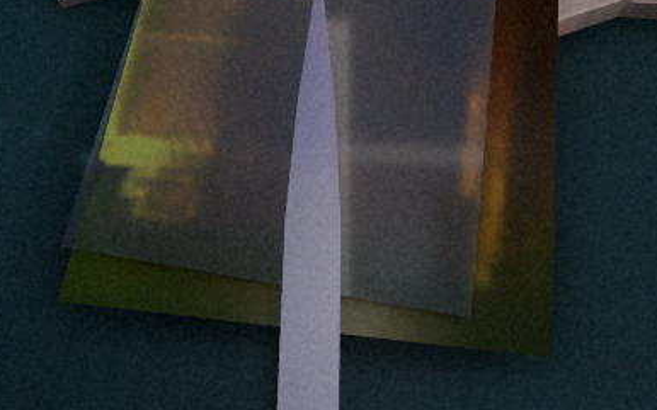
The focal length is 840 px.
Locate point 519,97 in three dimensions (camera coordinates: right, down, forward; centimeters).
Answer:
(4.9, -2.7, 21.5)

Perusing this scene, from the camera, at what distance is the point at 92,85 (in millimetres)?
225

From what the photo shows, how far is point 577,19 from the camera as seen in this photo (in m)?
0.235

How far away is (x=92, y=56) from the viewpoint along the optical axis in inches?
9.02

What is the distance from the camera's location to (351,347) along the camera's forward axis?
0.640ft

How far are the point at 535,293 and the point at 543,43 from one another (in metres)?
0.071

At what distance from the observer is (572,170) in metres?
0.220

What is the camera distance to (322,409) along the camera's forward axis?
11.3cm

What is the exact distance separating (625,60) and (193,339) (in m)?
0.142

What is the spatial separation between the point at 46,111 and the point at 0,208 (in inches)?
1.17

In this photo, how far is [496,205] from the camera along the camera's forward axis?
200mm

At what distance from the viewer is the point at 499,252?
195 millimetres

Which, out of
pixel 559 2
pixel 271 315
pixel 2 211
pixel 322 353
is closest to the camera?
pixel 322 353

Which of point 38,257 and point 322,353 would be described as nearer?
point 322,353

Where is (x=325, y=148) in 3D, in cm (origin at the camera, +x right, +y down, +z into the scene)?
(0.0, -0.9, 13.1)

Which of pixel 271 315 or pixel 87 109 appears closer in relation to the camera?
pixel 271 315

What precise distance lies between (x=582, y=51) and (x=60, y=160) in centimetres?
14.5
